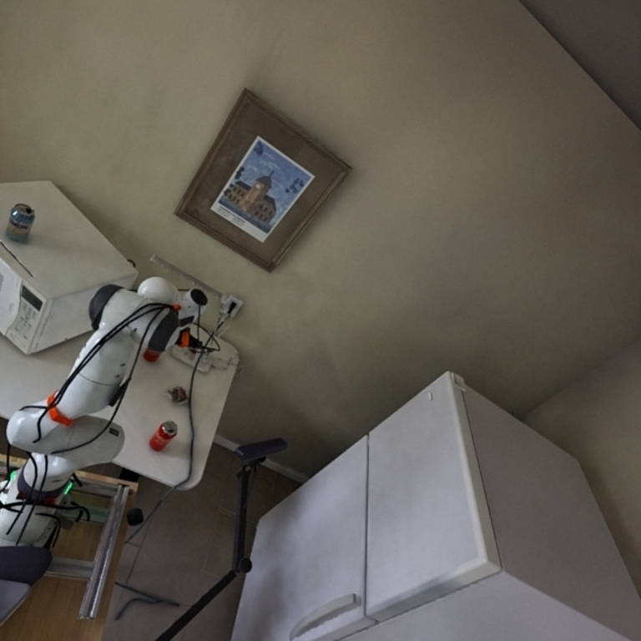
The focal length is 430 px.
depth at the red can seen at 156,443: 1.6 m
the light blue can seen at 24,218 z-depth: 1.4 m
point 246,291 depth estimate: 2.0 m
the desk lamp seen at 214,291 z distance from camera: 1.8 m
